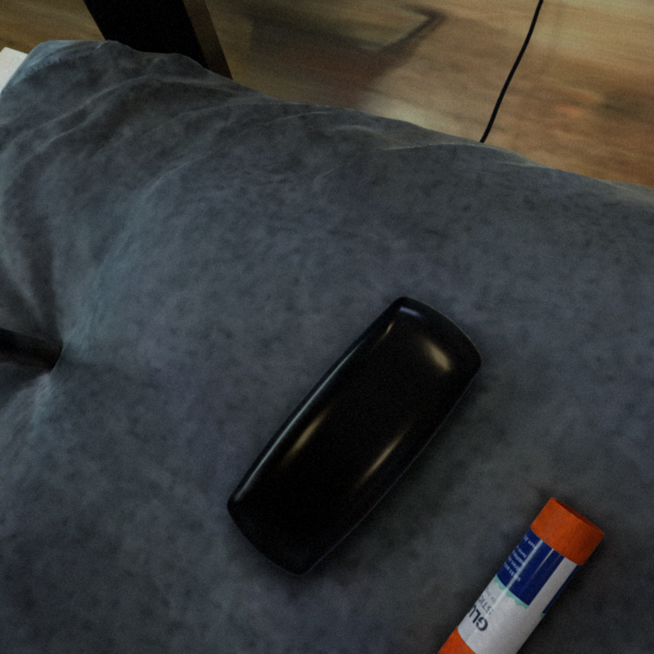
Estimate the camera's range to the glue stick @ <505, 608>. Estimated at 28.9 centimetres.
What distance is there between the glue stick @ <505, 608> and the black case @ <368, 444>? Just about 9.7 centimetres.
How far is the point at <375, 633> from me, looking through this camera? Estimated at 32.4 centimetres.
How far away does the point at <325, 251> sit from the point where this was shot? The depth is 39.3 centimetres.
Could you tell me how far apart the point at <52, 401> and the point at <465, 441> really are? Just about 25.9 centimetres.
